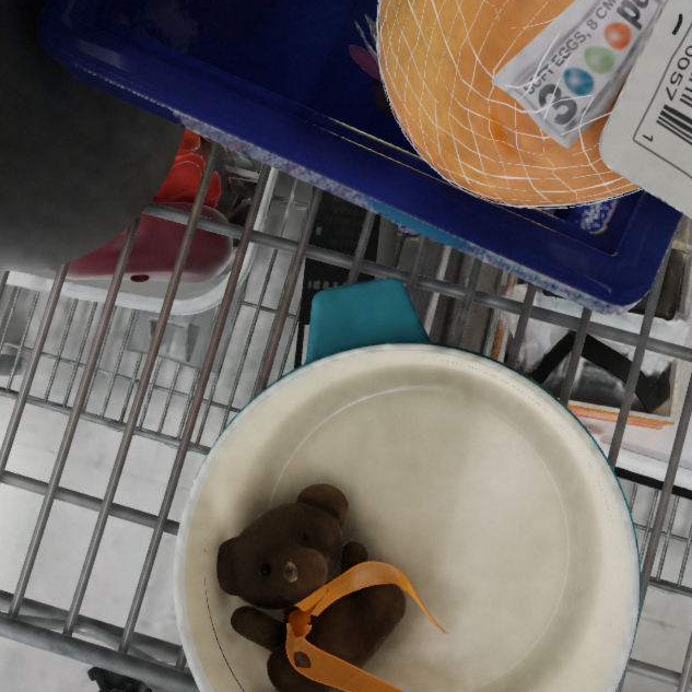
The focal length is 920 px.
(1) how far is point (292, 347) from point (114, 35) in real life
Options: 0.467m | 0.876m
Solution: 0.876m
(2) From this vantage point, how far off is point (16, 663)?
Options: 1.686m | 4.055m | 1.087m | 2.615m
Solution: 1.087m
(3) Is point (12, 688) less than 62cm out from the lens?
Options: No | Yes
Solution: No
